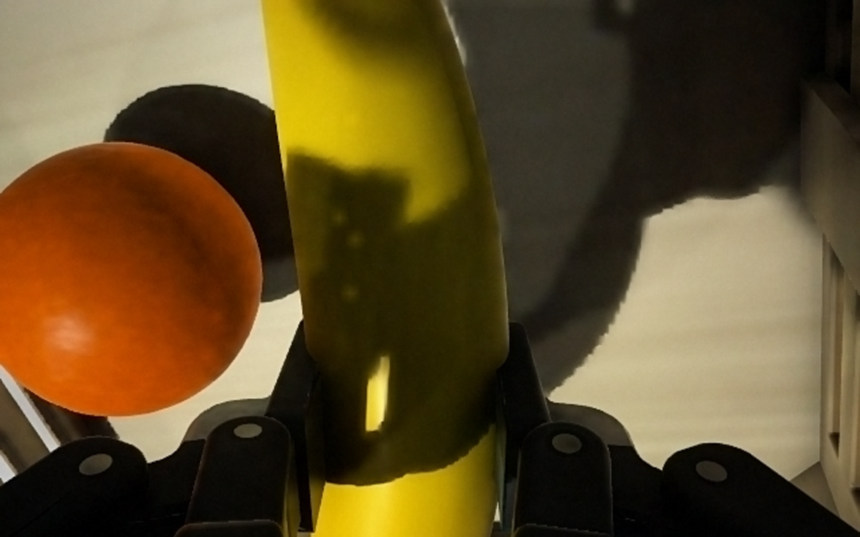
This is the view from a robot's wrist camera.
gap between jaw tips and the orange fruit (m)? 0.076
